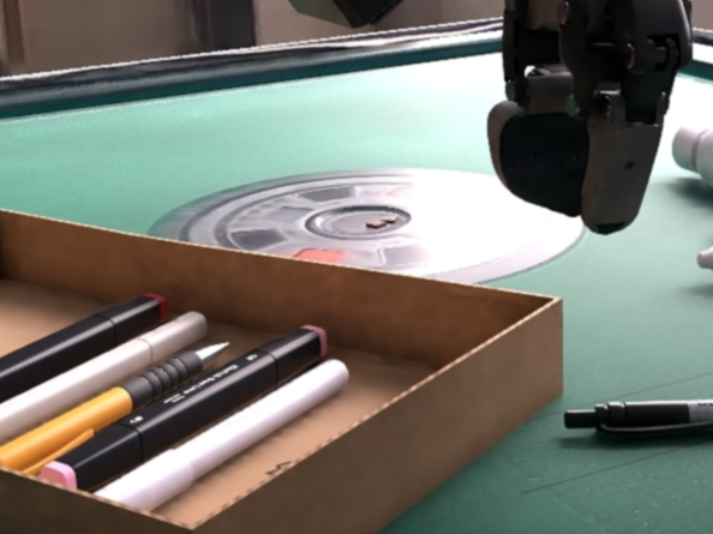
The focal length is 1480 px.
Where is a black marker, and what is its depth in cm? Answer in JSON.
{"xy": [156, 418], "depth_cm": 54.5}
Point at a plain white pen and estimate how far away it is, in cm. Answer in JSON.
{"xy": [132, 358], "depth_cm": 62.0}
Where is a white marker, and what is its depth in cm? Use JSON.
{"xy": [208, 449], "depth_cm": 52.6}
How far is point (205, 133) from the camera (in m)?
1.065
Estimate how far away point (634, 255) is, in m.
0.762
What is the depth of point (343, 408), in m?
0.582
